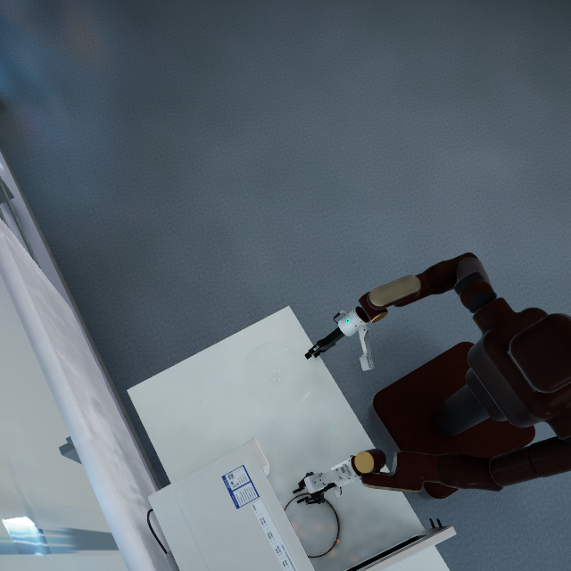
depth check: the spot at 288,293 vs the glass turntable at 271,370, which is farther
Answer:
The spot at 288,293 lies farther out.
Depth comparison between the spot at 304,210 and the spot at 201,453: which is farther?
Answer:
The spot at 304,210 is deeper.
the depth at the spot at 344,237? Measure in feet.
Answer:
The depth is 10.2 feet.
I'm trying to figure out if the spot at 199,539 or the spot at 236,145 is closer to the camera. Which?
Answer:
The spot at 199,539 is in front.
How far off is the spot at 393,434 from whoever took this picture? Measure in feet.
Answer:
Estimated at 8.1 feet.
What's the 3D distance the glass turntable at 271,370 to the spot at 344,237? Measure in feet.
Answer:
Around 4.0 feet.
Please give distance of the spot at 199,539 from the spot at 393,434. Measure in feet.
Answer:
They're about 3.6 feet apart.
